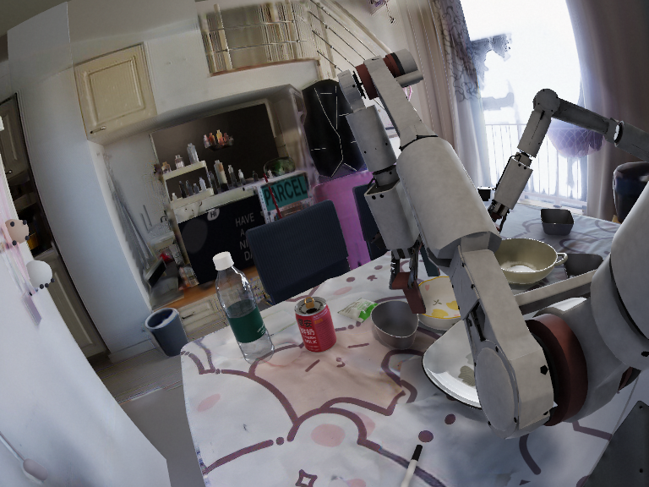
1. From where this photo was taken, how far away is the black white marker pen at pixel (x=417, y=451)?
The camera is 32.6 centimetres from the black white marker pen at pixel (x=417, y=451).
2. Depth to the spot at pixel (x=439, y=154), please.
Depth: 22.1 centimetres.
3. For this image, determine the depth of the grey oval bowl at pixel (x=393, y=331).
Its depth is about 57.6 centimetres.
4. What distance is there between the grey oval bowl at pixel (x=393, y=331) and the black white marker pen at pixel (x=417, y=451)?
They're about 26.8 centimetres apart.
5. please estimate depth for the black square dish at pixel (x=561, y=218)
Around 79.9 centimetres.
